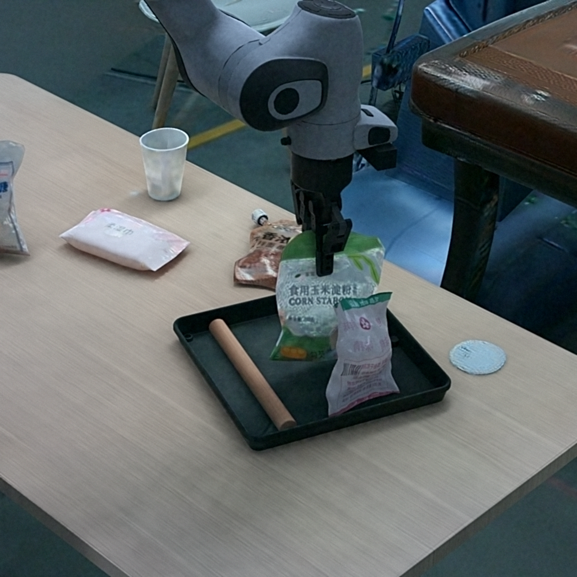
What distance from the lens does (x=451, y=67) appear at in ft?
8.72

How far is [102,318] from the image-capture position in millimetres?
2084

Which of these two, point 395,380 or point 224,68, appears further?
point 395,380

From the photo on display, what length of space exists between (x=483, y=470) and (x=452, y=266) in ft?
4.27

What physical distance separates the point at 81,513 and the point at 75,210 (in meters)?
0.71

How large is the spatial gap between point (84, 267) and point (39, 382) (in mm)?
286

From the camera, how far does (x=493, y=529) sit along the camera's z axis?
9.139 feet

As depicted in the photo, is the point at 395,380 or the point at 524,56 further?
the point at 524,56

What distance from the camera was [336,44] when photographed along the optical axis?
1.69 metres

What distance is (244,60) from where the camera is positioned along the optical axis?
1.67m

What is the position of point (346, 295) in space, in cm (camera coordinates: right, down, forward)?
(7.4, 0.8, 190.5)

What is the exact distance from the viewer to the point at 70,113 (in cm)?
261.9

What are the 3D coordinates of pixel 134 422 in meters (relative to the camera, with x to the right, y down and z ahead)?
(-0.194, 0.168, 1.887)

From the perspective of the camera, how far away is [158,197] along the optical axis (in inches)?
92.78

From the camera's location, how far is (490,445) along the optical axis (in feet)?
6.08

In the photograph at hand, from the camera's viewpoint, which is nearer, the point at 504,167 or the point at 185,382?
the point at 185,382

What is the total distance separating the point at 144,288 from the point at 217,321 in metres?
0.17
